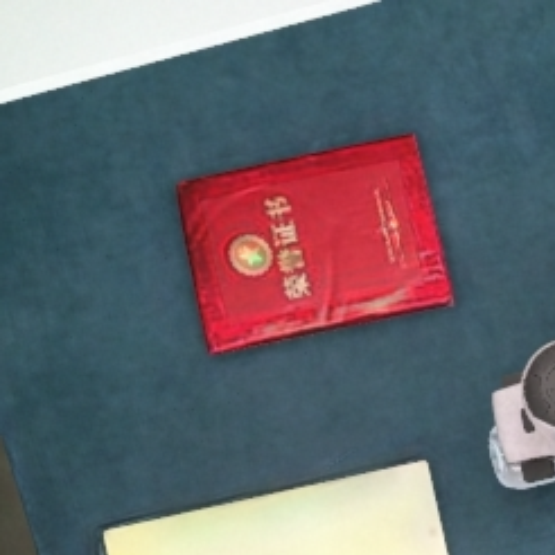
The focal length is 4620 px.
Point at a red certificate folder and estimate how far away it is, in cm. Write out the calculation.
Location: (312, 235)
Endpoints: (192, 268), (435, 218)
Apparent size = √((435 - 192)² + (268 - 218)²) = 248 px
Physical size ≈ 21.8 cm
Depth = focal length × physical size / apparent size = 4620 × 21.8 / 248 = 406.1 cm
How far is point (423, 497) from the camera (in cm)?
406.1
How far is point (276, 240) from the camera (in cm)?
406.1
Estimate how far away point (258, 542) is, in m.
4.047
